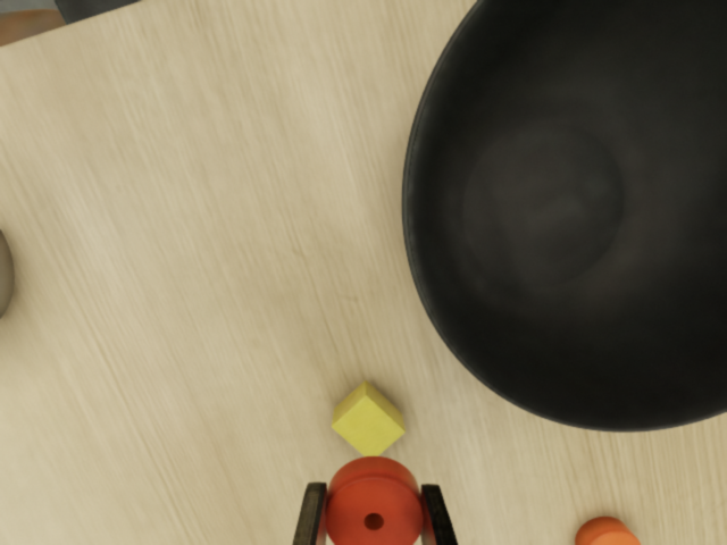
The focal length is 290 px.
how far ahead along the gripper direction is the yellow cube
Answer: Approximately 0.049 meters.
